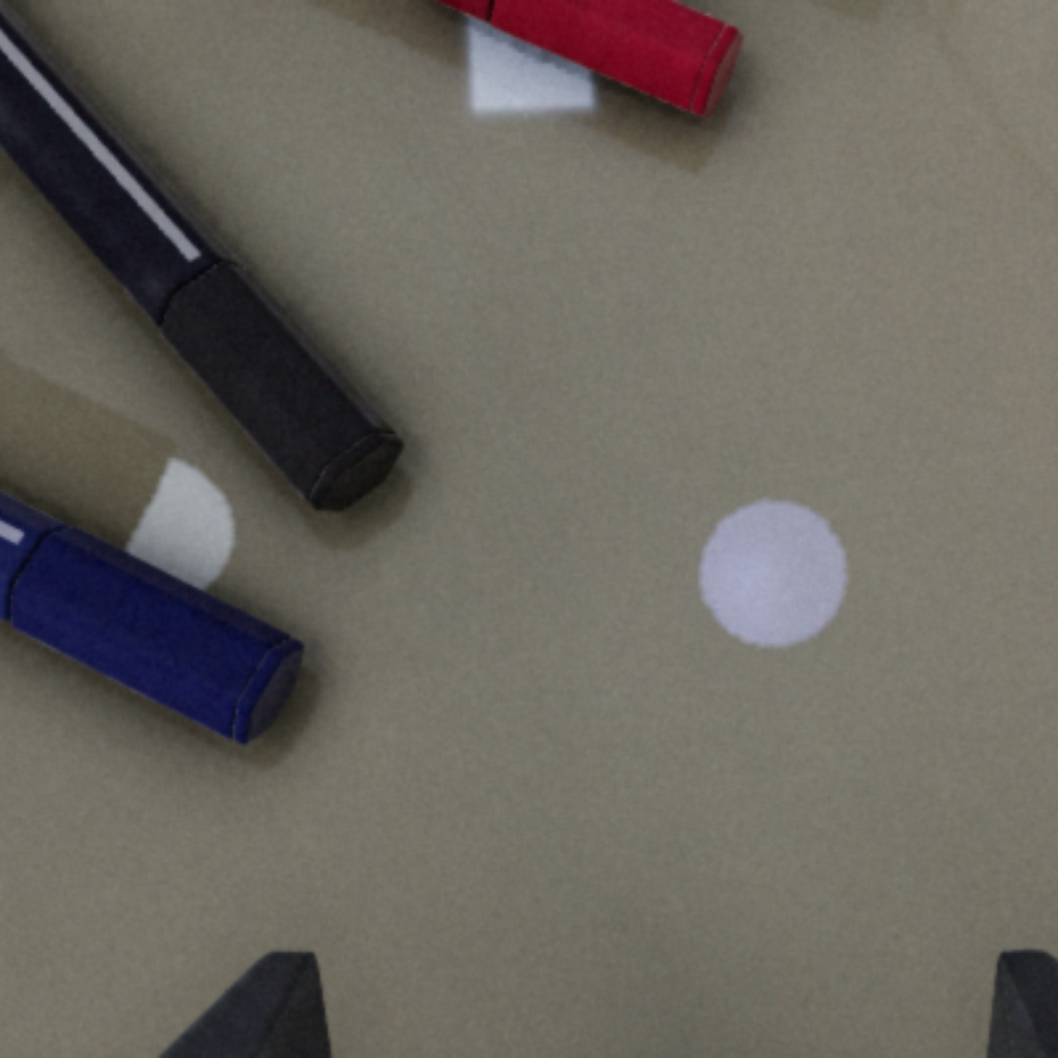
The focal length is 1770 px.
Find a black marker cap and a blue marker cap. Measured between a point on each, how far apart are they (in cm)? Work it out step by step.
Black marker cap: pixel (302, 432), depth ≈ 17.5 cm
Blue marker cap: pixel (170, 659), depth ≈ 16.7 cm
Offset across the image ≈ 2.4 cm
Depth offset = 17.5 - 16.7 = 0.8 cm
Distance = sqrt(offset across the image^2 + depth offset^2) = sqrt(2.4^2 + 0.8^2) = 2.5 cm
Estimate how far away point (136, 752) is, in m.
0.17
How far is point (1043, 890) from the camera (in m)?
0.18
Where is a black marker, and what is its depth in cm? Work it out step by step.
Position in the image: (141, 231)
Edges: (18, 167), (95, 101)
Size in pixels = sqrt((95 - 18)^2 + (167 - 101)^2) = 101 px
Real size ≈ 1.1 cm
Distance from the camera = focal length * real size / size in pixels = 1770 * 1.1 / 101 = 19.3 cm
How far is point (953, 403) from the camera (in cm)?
19.3
